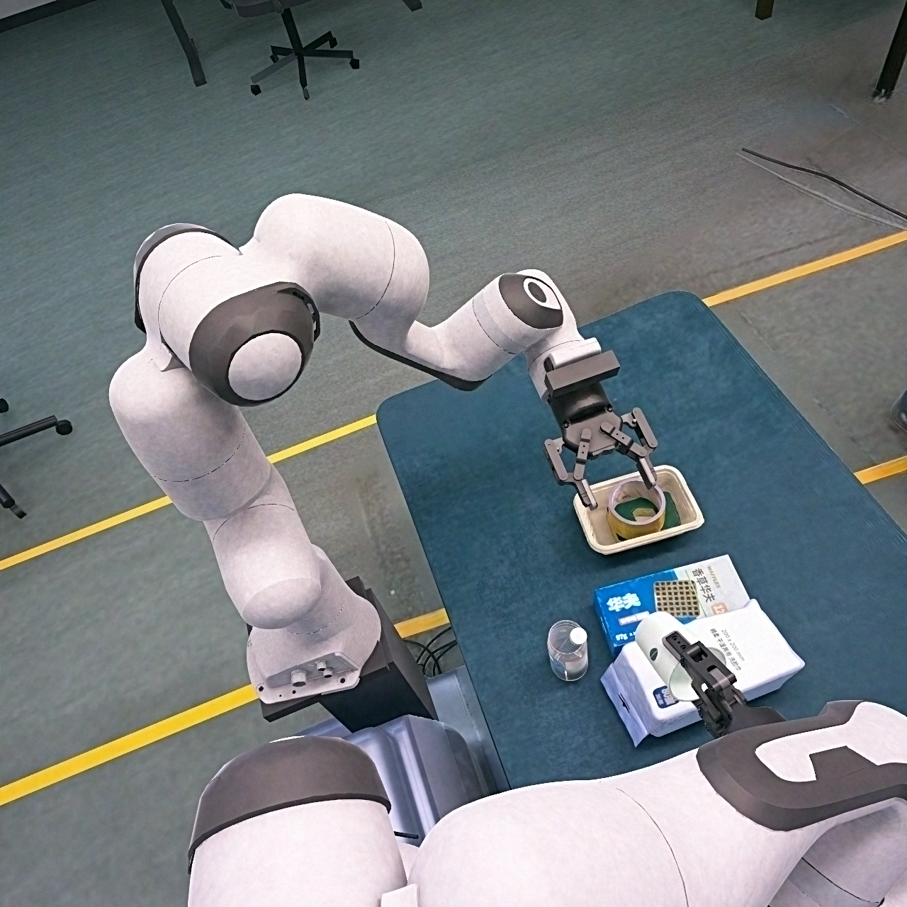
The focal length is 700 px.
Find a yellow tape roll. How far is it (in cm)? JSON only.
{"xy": [642, 529], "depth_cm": 111.4}
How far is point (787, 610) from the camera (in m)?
1.063
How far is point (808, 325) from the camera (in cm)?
233.8
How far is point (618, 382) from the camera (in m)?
1.378
